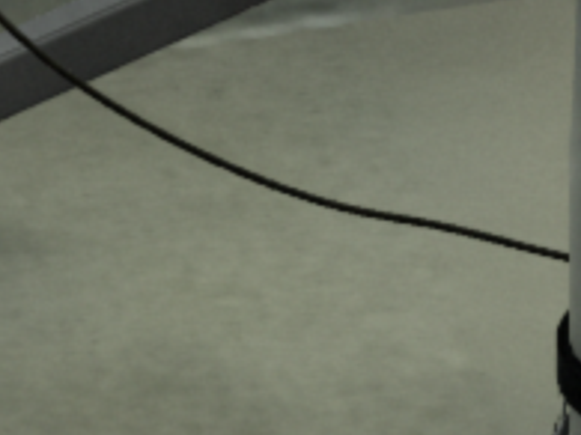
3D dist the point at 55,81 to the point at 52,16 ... 0.02m
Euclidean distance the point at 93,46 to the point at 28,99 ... 0.03m
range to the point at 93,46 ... 1.78m
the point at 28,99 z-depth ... 1.77m
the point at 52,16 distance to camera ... 1.78m
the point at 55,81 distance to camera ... 1.77m
